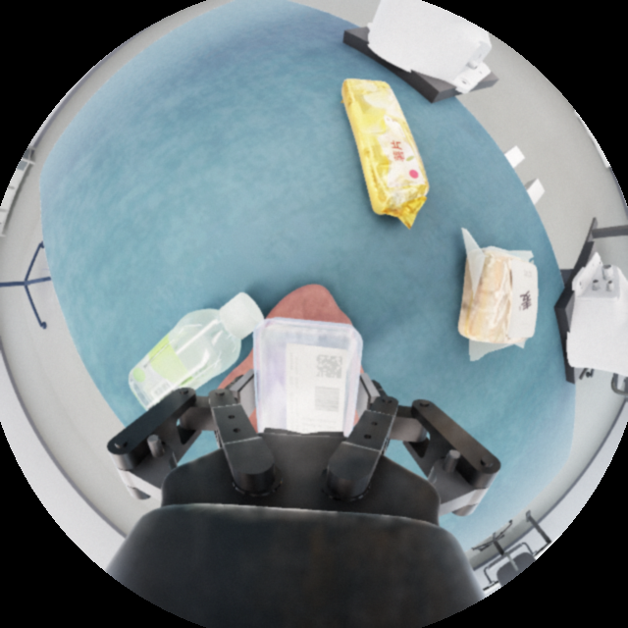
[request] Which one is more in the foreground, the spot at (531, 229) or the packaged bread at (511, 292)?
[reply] It looks like the packaged bread at (511, 292) is nearer.
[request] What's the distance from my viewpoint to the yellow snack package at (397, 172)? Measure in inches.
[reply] Roughly 6.3 inches from the viewpoint.
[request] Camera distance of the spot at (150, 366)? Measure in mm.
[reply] 159 millimeters or so.
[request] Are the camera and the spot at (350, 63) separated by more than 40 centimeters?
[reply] nope
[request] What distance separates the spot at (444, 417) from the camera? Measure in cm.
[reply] 8.3 centimeters.
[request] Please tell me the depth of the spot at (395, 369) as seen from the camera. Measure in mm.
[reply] Looks like 213 millimeters.
